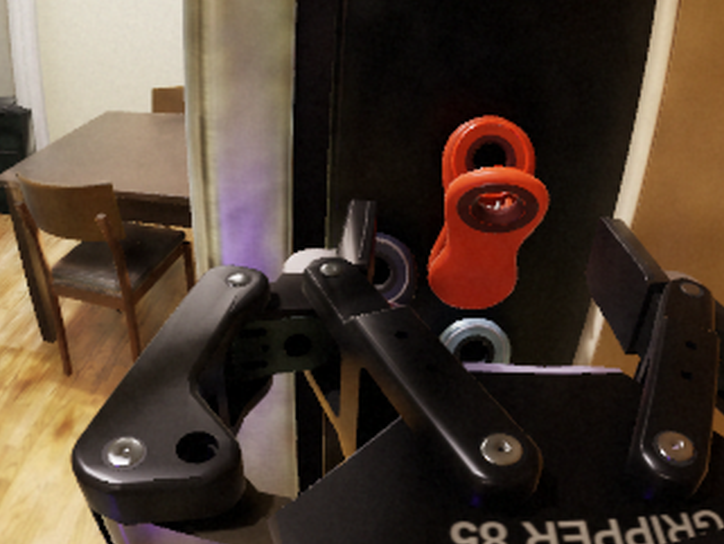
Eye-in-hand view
Is the fridge at (231, 5) more distant from the camera than 10 cm?
yes

What's the distance to the chair at (129, 262) from the camera position? Measure in centimetres. No need to be exact.
around 196 cm

Seen from the camera, which is farther off, pixel (253, 493) or pixel (307, 145)?
pixel (307, 145)

If you stretched a string from the chair at (129, 262) straight to the fridge at (231, 5), how long would it be? Measure in centimetres. No need to be exact.
around 193 cm

Depth to the red clip at (486, 224), please. Measure in centimetres. No need to be exact.
around 19 cm

the camera and pixel (449, 59) less than 40 cm apart?
yes

